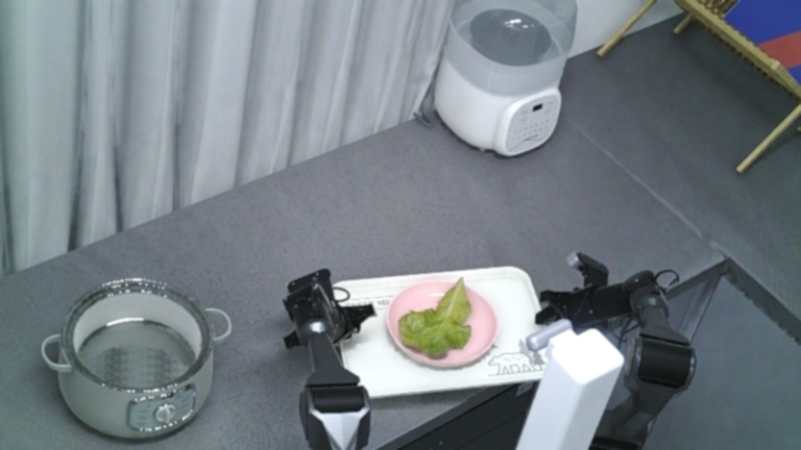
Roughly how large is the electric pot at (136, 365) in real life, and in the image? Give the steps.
Real size ~ 27.3 cm
Edge pixels: (95, 429), (167, 284)
Apparent size = sqrt((167 - 95)**2 + (429 - 284)**2) = 162 px
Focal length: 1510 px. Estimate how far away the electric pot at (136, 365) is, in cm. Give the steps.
Depth = focal length * real size / apparent size = 1510 * 27.3 / 162 = 254.5 cm
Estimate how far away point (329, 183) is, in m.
2.99
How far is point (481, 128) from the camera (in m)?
3.06
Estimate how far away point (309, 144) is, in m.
3.00
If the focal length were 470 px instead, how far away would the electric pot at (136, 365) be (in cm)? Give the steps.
Depth = focal length * real size / apparent size = 470 * 27.3 / 162 = 79.2 cm
